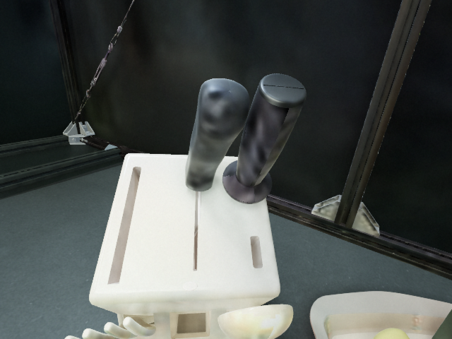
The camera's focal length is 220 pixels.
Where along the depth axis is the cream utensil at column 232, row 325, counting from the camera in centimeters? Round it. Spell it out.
Eight centimetres
